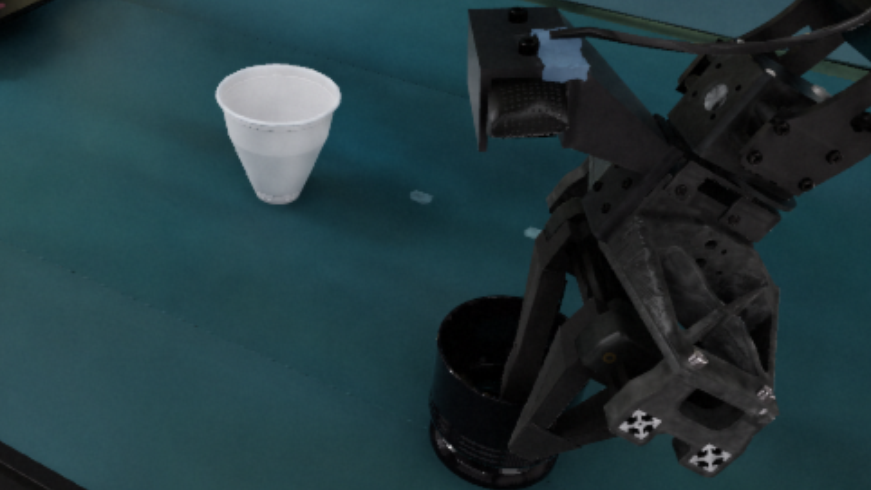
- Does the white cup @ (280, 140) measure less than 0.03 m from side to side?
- no
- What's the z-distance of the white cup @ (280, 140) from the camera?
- The camera is 0.561 m from the white cup @ (280, 140).
